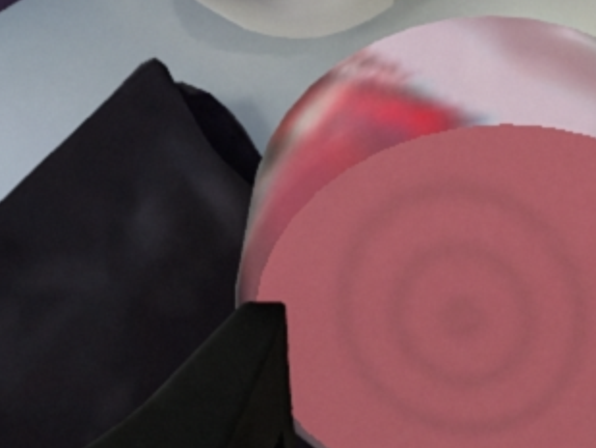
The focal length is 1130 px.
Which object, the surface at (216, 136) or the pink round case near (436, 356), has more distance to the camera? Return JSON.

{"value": "surface at (216, 136)"}

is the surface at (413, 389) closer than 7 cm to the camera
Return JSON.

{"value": false}

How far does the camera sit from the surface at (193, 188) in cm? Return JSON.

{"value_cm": 29.6}

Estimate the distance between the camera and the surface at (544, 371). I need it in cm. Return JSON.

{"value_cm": 10.4}

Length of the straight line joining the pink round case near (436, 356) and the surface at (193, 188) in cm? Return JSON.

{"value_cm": 19.7}

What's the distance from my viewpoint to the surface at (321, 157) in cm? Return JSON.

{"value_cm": 9.4}

